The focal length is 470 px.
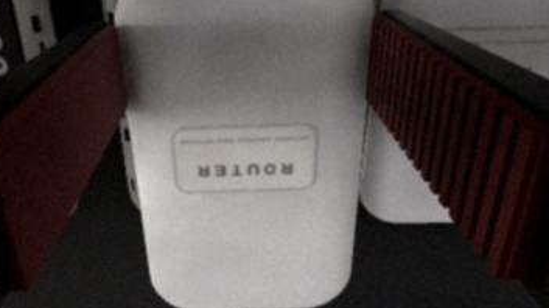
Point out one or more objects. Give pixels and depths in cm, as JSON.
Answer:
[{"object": "white rounded slab", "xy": [271, 84], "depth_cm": 11.8}]

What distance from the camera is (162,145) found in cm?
12.3

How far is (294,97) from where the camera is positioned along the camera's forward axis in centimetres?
12.0

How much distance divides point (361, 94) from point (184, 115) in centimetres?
4.6

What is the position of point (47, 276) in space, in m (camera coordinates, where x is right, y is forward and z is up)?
(-0.097, 0.190, -0.051)

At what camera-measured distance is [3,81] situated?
0.07m

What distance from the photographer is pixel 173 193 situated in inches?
5.13

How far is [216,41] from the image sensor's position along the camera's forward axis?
11.1cm

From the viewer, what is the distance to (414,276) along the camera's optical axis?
0.20m

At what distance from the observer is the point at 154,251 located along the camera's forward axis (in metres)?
0.14

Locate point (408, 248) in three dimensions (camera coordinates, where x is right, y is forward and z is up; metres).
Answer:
(0.052, 0.196, -0.037)

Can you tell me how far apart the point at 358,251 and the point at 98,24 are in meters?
0.14

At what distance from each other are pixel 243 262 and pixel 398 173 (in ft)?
0.19

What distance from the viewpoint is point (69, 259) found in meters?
0.19

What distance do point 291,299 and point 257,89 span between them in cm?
7.2
